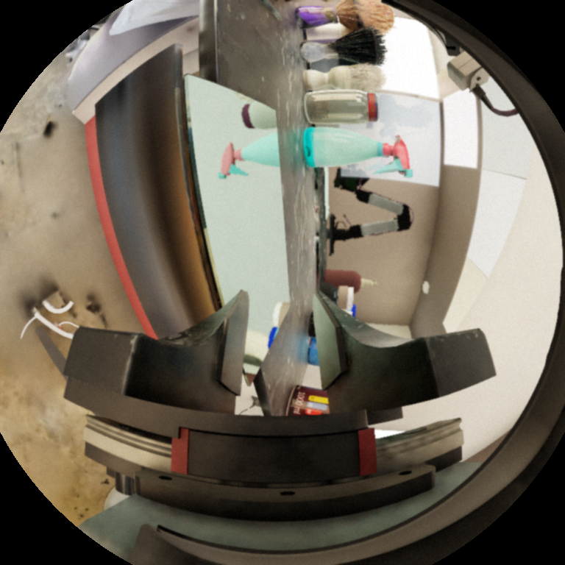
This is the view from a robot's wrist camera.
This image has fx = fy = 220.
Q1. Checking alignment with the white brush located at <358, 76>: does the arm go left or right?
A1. right

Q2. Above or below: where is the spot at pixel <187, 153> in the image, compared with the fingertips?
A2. above

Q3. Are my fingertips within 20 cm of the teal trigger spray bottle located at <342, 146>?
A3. no

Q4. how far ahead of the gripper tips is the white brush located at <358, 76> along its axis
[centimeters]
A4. 39.9 cm

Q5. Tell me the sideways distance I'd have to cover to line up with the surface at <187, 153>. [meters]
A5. left: 0.074 m

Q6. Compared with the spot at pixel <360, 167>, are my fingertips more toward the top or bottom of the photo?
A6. bottom

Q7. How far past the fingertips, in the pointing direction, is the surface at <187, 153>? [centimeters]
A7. 9.1 cm

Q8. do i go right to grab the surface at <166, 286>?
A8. no

